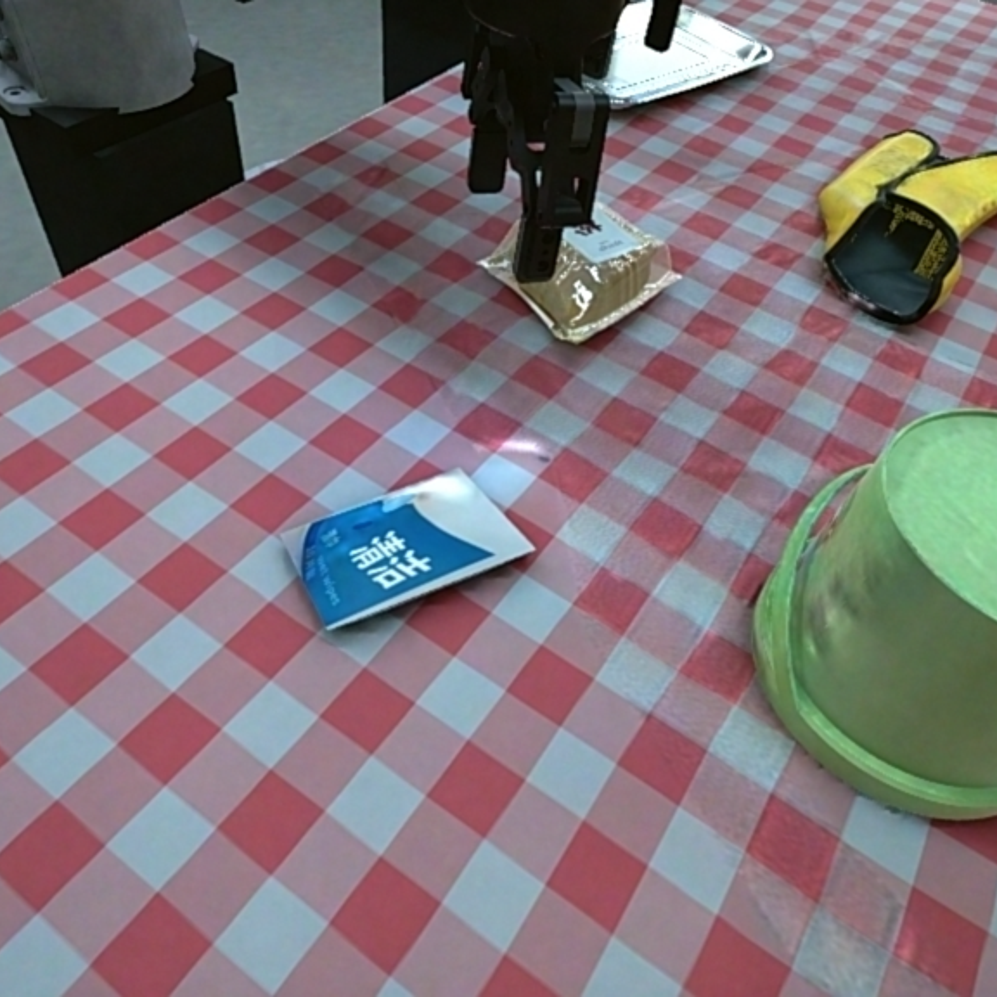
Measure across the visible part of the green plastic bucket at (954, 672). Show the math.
True size ~ 15.9 cm
Edge pixels: (959, 408), (959, 787)
Size in pixels = 787 - 408 = 379 px
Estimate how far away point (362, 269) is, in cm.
58.5
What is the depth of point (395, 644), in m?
0.393
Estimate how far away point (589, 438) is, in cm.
49.2
